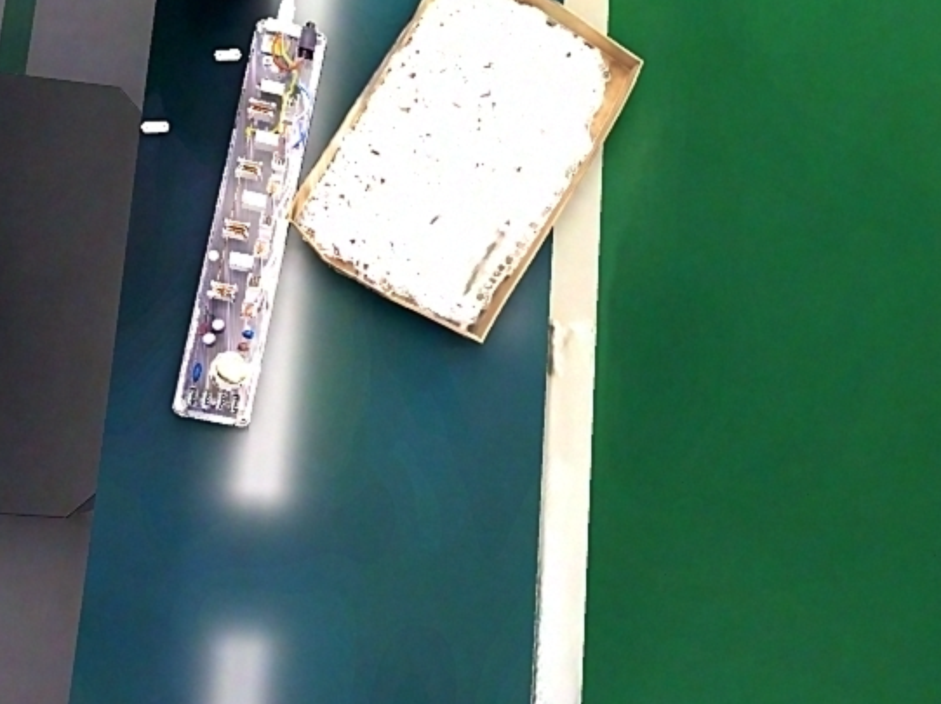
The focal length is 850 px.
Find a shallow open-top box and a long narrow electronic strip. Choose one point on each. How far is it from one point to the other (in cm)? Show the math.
Shallow open-top box: pixel (595, 39), depth: about 74.6 cm
Long narrow electronic strip: pixel (273, 105), depth: about 69.4 cm
Difference in the image plane: about 28.4 cm
Depth difference = 74.6 - 69.4 = 5.2 cm
Total distance = sqrt(difference in the image plane^2 + depth difference^2) = sqrt(28.4^2 + 5.2^2) = 28.9 cm
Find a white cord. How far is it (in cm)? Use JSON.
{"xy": [289, 13], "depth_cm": 71.2}
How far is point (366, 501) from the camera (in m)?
0.691
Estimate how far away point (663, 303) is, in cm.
75.6
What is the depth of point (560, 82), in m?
0.740
